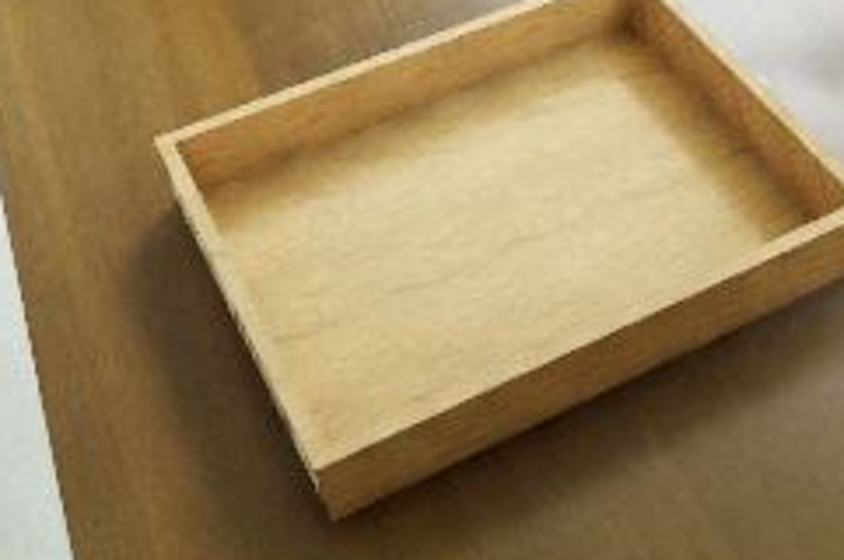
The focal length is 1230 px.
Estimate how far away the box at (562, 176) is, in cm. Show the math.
Physical span ≈ 28.8 cm
Opposite edges: (241, 331), (766, 79)
Span in pixels = sqrt((766 - 241)^2 + (331 - 79)^2) = 582 px
Depth = focal length * physical span / span in pixels = 1230 * 28.8 / 582 = 60.9 cm
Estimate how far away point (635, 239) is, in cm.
61.2
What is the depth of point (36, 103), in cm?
70.1
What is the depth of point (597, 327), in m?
0.53
